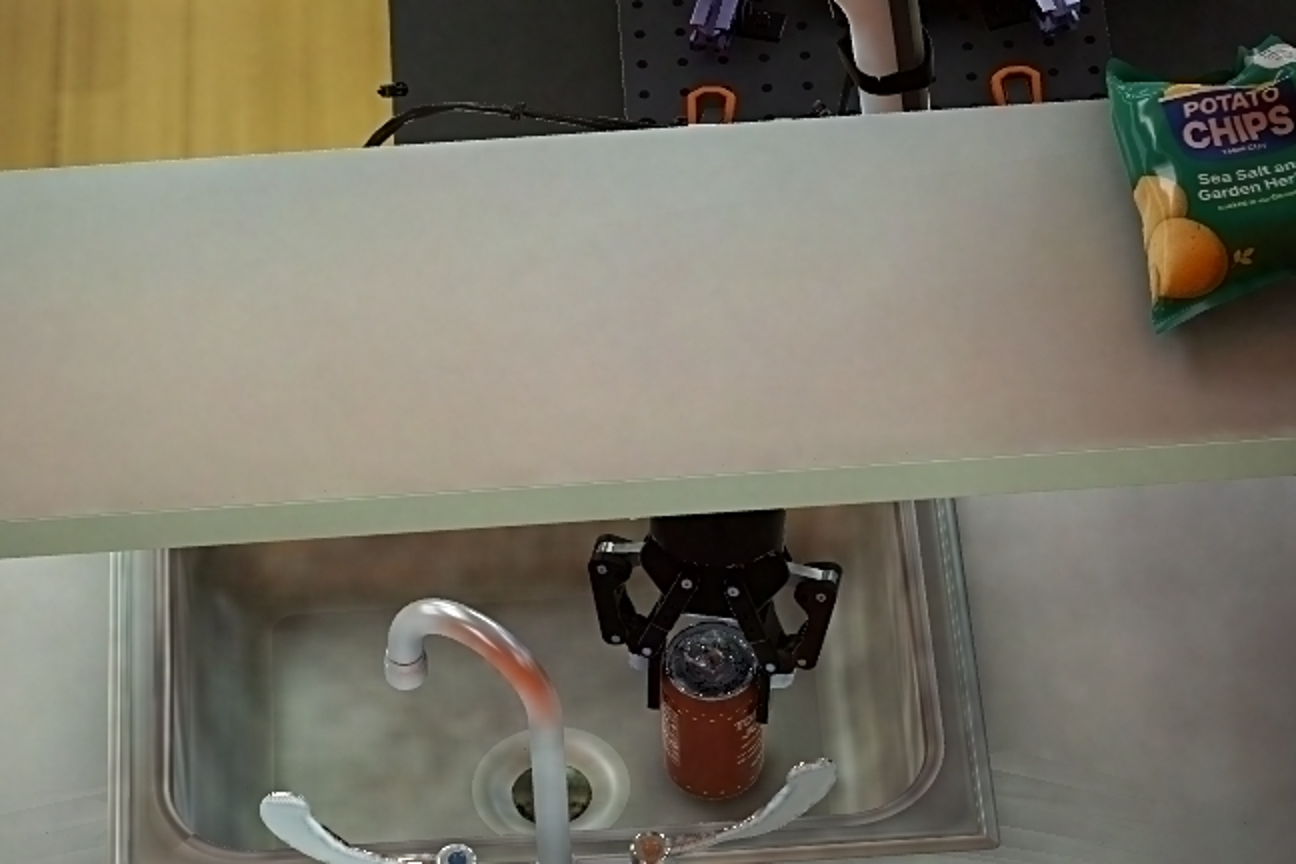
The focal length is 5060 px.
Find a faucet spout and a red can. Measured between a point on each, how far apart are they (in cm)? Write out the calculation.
Faucet spout: pixel (447, 615), depth ≈ 254.4 cm
Red can: pixel (725, 707), depth ≈ 282.9 cm
Offset across the image ≈ 16.3 cm
Depth offset = 282.9 − 254.4 = 28.5 cm
Distance = √(offset across the image² + depth offset²) = √(16.3² + 28.5²) = 32.8 cm
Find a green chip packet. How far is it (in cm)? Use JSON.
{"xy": [1217, 143], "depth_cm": 230.6}
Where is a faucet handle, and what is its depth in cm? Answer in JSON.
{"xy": [797, 801], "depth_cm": 265.8}
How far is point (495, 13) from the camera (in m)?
3.20
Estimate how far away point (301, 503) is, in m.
2.26
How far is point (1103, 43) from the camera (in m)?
3.15
